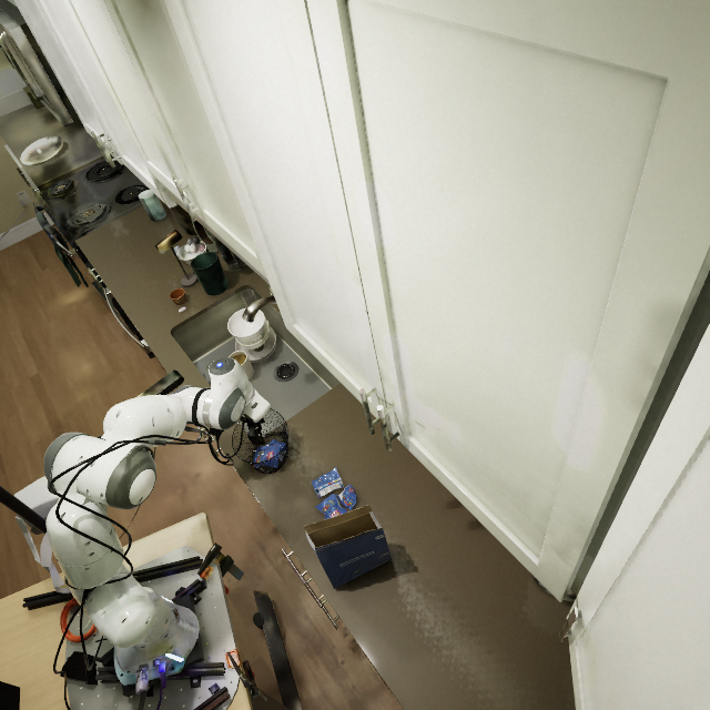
<question>Does the spot at x=265, y=85 appear closer to the camera than the blue snack box located at x=362, y=550 in this picture? (Y/N)</question>
<answer>Y</answer>
<question>From where this photo was taken, how far away is the blue packet located at x=328, y=480?</question>
<answer>1635 mm</answer>
<question>Say which is more distant from the camera: the spot at x=270, y=449 or the cabinet door located at x=288, y=182.</question>
<answer>the spot at x=270, y=449</answer>
<question>Which is at a greater distance from the camera, the spot at x=444, y=353 or the spot at x=546, y=195?</question>
<answer>the spot at x=444, y=353</answer>
<question>Does the spot at x=383, y=609 sit beyond the 2700 mm mark from the camera? (Y/N)</question>
<answer>N</answer>
<question>Any idea how far the blue snack box located at x=362, y=550 is from the spot at x=352, y=64?</question>
<answer>1108 mm</answer>
<question>When you look at this picture and think about how far things are from the camera, which would you say is nearer, the spot at x=627, y=298 or the spot at x=352, y=64?</question>
<answer>the spot at x=627, y=298</answer>
<question>Distance from the cabinet door located at x=288, y=182 to the blue packet located at x=328, y=480?</question>
<answer>990 mm</answer>
